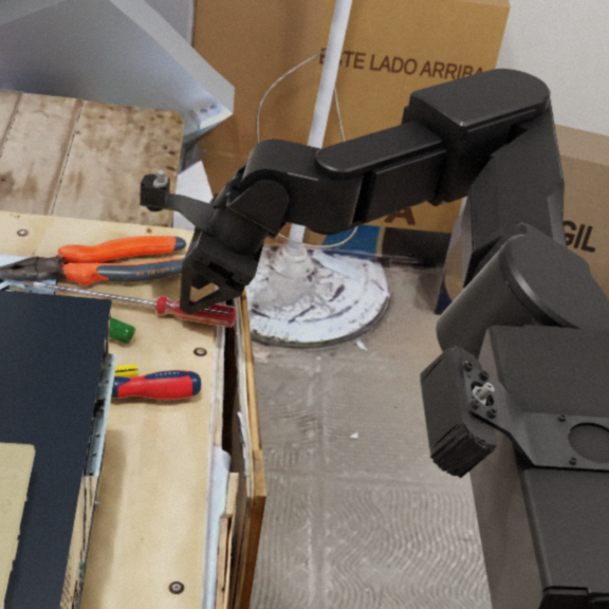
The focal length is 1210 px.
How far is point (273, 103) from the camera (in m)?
2.715
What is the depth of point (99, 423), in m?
0.986
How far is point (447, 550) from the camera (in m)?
2.386
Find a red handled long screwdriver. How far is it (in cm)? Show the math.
Pixel: (206, 315)
Edge pixels: (20, 281), (235, 317)
Apparent size = sqrt((235 - 20)**2 + (317 - 281)**2) = 218 px
True size ~ 23.0 cm
Distance = focal length * true size / apparent size = 1210 * 23.0 / 218 = 127.7 cm
